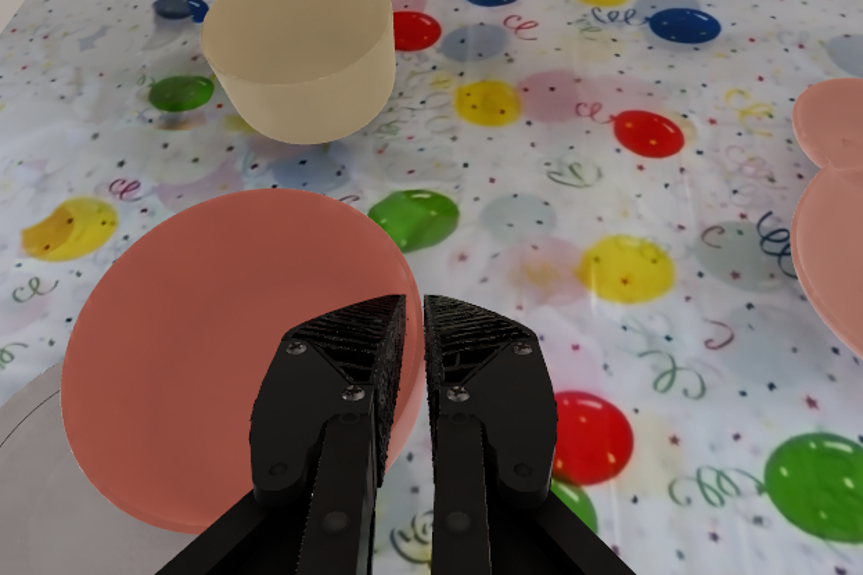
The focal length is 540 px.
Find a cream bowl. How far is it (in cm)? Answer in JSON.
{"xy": [294, 65], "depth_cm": 36.0}
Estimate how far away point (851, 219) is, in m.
0.274
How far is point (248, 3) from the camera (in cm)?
33.1
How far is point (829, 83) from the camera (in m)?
0.290
